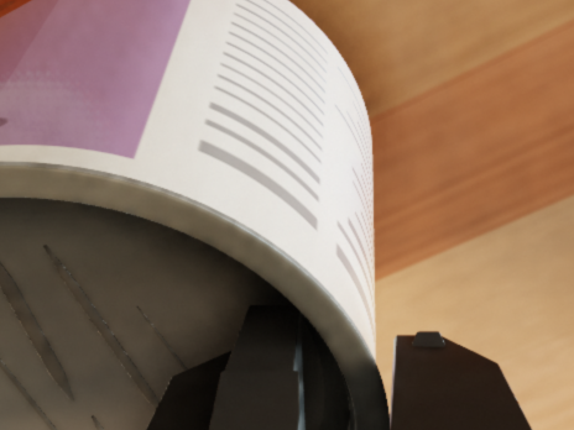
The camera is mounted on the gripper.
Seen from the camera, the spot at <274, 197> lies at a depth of 9.4 centimetres.
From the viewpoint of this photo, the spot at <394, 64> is 15.2 centimetres away.
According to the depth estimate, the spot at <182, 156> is 9.0 centimetres from the camera.
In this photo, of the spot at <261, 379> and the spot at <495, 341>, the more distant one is the spot at <495, 341>.
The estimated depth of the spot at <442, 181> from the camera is 16.4 centimetres.
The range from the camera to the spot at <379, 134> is 15.9 centimetres.
